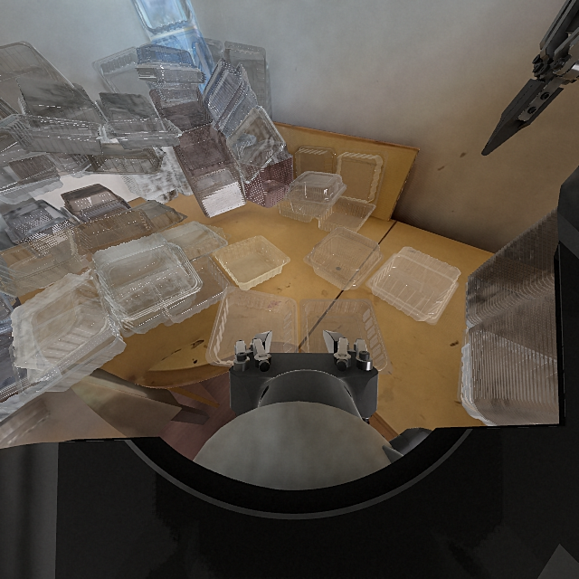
How far into the scene is the clear plastic container near (424, 289), counting from the camera?
Answer: 0.252 metres
point (121, 402) further than 0.2 metres from cam
Yes or no?
Answer: yes
i need the depth for point (573, 514)
Answer: 0.011 metres
